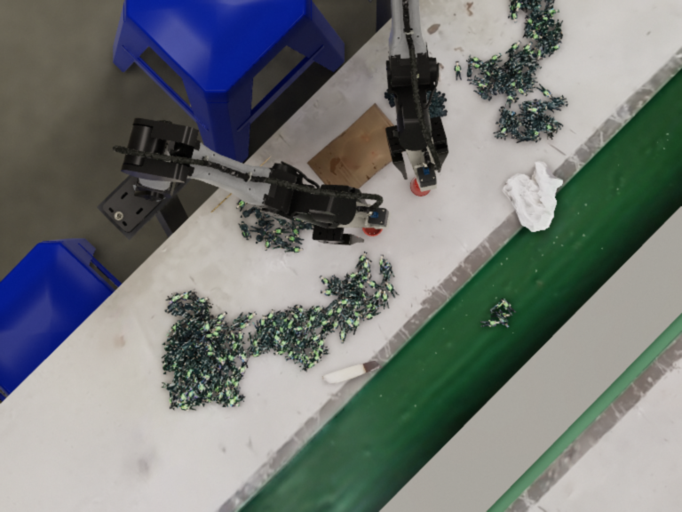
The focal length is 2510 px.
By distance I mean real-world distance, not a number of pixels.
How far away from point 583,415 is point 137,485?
2.657 ft

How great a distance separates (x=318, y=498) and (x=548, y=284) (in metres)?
0.565

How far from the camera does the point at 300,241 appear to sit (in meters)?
4.548

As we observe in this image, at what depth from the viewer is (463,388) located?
14.808ft

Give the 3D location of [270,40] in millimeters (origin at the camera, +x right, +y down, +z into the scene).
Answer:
(-137, -419, 4884)

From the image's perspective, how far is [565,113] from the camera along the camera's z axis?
4.574 metres

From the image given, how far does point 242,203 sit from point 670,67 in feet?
2.683

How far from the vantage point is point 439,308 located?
4.528m

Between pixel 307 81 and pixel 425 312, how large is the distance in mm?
959

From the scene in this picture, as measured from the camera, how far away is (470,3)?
4604 millimetres

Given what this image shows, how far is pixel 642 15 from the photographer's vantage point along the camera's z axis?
459.7 centimetres

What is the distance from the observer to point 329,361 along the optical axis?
4.518 m

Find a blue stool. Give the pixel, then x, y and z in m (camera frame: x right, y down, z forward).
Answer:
(226,65), at (-0.223, -0.370, 4.878)

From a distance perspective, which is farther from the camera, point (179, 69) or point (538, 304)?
point (179, 69)

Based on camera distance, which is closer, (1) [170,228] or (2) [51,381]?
(2) [51,381]

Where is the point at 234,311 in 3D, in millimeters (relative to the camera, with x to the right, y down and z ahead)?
(-191, 100, 4532)

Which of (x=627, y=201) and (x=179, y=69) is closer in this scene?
(x=627, y=201)

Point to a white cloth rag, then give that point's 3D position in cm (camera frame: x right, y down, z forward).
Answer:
[540,198], at (35.9, -10.3, 452.6)

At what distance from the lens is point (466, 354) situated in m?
4.522
